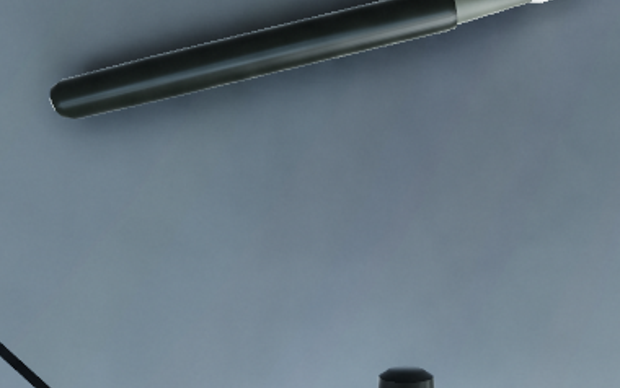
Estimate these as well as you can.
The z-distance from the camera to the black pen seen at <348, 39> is 13 cm.
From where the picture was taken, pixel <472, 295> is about 13 cm away.
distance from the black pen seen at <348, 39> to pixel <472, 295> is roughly 7 cm
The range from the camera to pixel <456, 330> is 13 cm.
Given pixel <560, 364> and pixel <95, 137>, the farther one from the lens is pixel <95, 137>.
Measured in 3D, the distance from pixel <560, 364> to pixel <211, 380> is 9 cm.
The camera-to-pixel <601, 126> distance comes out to 13 cm.
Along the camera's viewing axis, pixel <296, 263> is 14 cm out.
